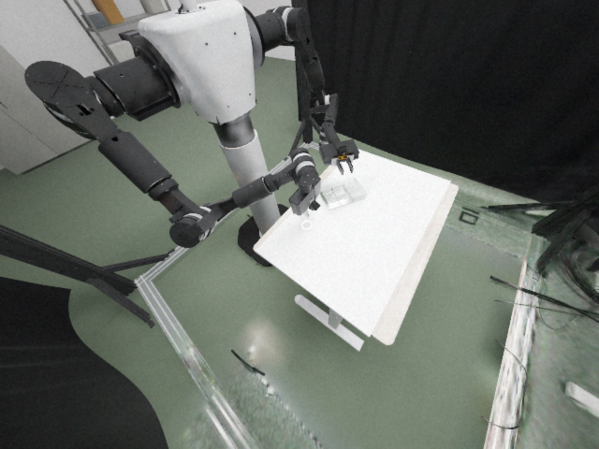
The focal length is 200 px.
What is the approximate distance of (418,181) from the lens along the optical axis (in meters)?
0.927

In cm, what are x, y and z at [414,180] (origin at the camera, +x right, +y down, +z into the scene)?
(55.0, -21.3, 93.7)

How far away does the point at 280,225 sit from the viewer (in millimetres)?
855

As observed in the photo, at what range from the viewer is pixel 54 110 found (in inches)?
17.13

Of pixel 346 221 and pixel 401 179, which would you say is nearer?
pixel 346 221

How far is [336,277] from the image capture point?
702 mm

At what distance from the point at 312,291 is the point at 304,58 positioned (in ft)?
3.296

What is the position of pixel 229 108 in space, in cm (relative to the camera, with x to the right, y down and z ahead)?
(-24.7, -41.2, 69.2)

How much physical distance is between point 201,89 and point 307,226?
595 mm

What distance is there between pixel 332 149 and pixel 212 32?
0.502 metres

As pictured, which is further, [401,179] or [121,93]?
[401,179]

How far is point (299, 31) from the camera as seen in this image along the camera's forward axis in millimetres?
771

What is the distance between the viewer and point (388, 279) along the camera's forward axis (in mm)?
681

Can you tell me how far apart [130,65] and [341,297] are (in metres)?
0.897

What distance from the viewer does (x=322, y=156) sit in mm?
786

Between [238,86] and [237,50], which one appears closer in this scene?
[237,50]

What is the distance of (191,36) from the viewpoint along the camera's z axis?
1.702ft
